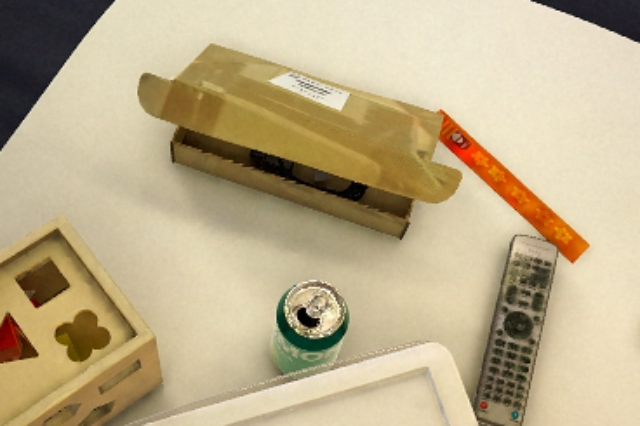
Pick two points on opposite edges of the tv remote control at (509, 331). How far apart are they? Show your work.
Real size ≈ 5.1 cm
Opposite edges: (490, 327), (540, 338)
Size in pixels = √((540 - 490)² + (338 - 327)²) = 51 px
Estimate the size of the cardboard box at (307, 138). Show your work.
Real size ≈ 32.2 cm
Opposite edges: (139, 82), (457, 188)
Size in pixels = √((457 - 139)² + (188 - 82)²) = 335 px
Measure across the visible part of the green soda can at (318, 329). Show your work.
Real size ≈ 6.4 cm
Opposite edges: (274, 322), (346, 334)
Size in pixels = √((346 - 274)² + (334 - 322)²) = 73 px
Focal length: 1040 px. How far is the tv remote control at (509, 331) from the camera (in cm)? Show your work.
Distance from the camera = focal length × real size / size in pixels = 1040 × 5.1 / 51 = 104.0 cm
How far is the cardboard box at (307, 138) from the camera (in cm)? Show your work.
Distance from the camera = focal length × real size / size in pixels = 1040 × 32.2 / 335 = 100.0 cm
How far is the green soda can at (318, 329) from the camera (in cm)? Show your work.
Distance from the camera = focal length × real size / size in pixels = 1040 × 6.4 / 73 = 91.2 cm
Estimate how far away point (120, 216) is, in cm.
105.6
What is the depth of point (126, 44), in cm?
113.6
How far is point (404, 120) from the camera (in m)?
1.049
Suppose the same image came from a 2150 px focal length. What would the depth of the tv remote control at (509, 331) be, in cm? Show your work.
Distance from the camera = focal length × real size / size in pixels = 2150 × 5.1 / 51 = 215.0 cm
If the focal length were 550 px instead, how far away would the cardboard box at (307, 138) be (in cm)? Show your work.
Distance from the camera = focal length × real size / size in pixels = 550 × 32.2 / 335 = 52.9 cm
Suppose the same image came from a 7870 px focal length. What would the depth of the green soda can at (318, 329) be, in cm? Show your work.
Distance from the camera = focal length × real size / size in pixels = 7870 × 6.4 / 73 = 690.0 cm
